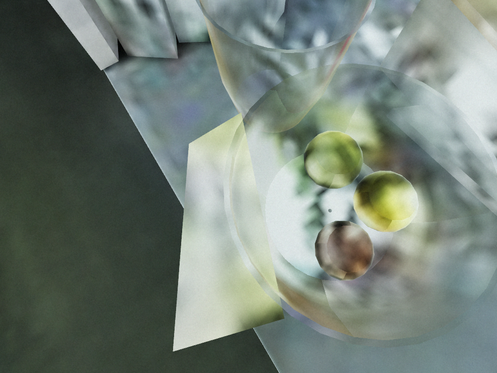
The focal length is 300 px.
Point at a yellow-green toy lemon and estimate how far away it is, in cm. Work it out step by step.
Position in the image: (373, 194)
Opposite edges: (363, 223), (407, 179)
Span in pixels = √((407 - 363)² + (223 - 179)²) = 62 px
Real span ≈ 3.8 cm
Distance from the camera = focal length × real span / span in pixels = 300 × 3.8 / 62 = 18.4 cm
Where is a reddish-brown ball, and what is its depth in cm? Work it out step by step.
Position in the image: (355, 256)
Opposite edges: (344, 220), (344, 280)
Span in pixels = 280 - 220 = 60 px
Real span ≈ 3.4 cm
Distance from the camera = focal length × real span / span in pixels = 300 × 3.4 / 60 = 17.0 cm
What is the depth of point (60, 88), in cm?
41.5
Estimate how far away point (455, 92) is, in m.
0.210
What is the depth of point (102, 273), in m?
0.335
